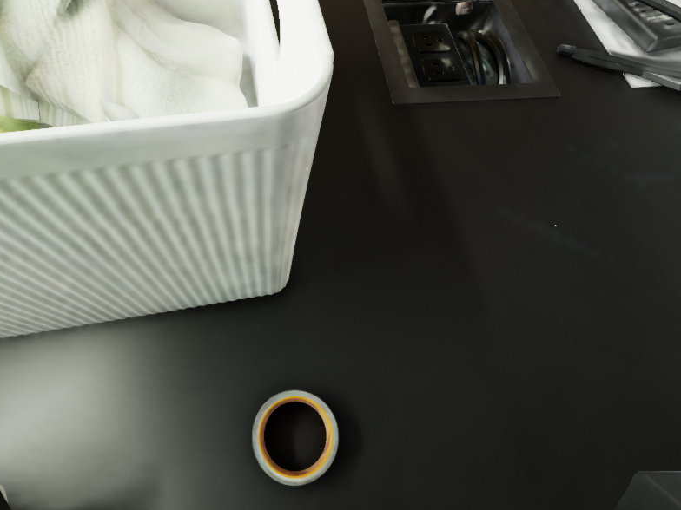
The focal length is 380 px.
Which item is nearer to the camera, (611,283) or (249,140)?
(249,140)

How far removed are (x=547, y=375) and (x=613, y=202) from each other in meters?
0.163

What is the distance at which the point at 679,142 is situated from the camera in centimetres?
36.1

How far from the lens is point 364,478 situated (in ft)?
0.671

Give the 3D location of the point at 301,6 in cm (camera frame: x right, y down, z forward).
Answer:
(-1.4, -8.6, 13.7)

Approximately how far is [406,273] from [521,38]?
0.299 m

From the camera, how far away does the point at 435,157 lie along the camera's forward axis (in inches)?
12.79

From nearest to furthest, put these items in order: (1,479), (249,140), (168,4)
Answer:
(249,140), (1,479), (168,4)

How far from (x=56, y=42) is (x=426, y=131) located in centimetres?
27.4

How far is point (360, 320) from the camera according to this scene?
0.818 ft

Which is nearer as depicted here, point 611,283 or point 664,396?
point 664,396

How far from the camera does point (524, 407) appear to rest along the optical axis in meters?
0.234

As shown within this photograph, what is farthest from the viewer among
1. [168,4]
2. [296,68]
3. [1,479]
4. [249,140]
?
[168,4]

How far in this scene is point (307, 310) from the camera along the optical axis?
0.249m

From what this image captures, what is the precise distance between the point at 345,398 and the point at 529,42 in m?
0.395

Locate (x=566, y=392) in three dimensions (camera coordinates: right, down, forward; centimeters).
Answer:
(14.1, 8.7, 24.2)

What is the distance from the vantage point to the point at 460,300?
264mm

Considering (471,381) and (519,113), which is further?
(519,113)

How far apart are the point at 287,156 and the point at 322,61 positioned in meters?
0.029

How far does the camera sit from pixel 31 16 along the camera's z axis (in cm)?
22.8

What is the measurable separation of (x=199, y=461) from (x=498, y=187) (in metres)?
0.290

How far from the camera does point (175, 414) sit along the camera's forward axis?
20.8 centimetres

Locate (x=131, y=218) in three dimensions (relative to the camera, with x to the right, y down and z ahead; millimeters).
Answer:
(-76, -13, 132)
